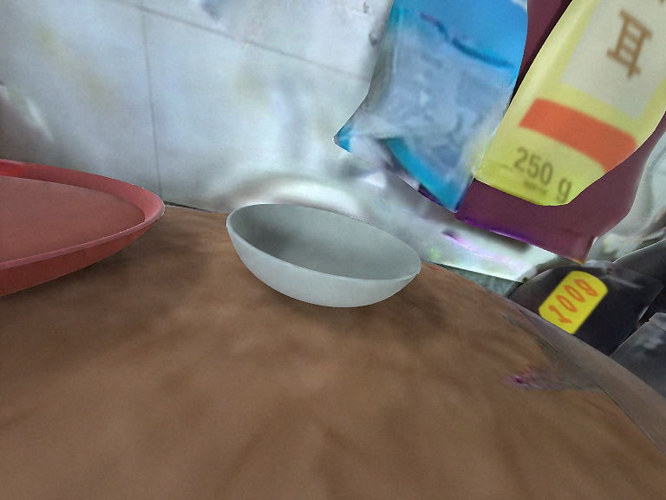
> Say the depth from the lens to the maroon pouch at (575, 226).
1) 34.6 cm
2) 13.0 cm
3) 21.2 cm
3
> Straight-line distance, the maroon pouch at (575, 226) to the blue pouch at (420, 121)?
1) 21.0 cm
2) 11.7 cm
1
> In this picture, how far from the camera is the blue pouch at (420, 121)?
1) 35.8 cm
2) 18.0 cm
2
